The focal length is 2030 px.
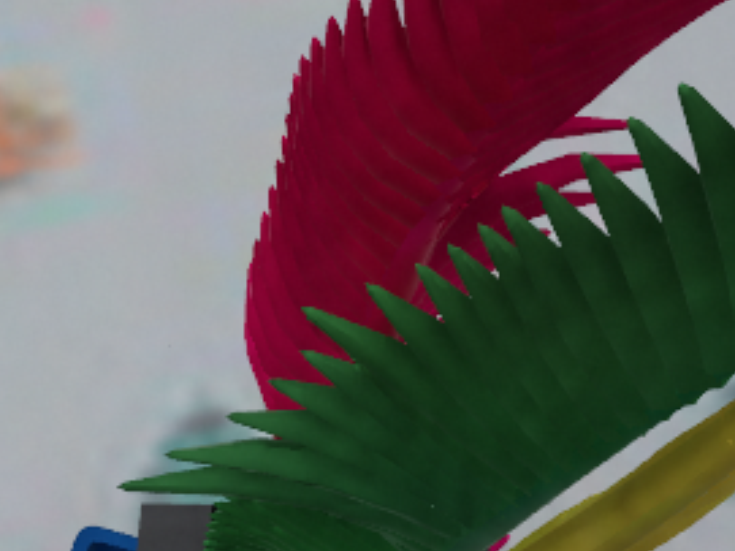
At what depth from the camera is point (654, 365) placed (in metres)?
0.07

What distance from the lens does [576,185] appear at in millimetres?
317

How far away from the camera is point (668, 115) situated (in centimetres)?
32.2

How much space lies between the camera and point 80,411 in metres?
0.30

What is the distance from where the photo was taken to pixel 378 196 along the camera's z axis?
0.308 ft

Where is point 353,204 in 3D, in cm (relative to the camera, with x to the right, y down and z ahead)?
(-0.1, -0.3, 9.5)

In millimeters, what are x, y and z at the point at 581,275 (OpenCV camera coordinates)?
(7, 0, 67)

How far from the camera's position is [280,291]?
10.5cm

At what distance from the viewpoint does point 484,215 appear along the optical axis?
0.11 m

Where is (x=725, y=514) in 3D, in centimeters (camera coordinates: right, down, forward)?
(5.2, 3.5, 29.8)

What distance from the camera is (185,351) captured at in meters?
0.30

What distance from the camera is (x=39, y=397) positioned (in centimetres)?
29.8
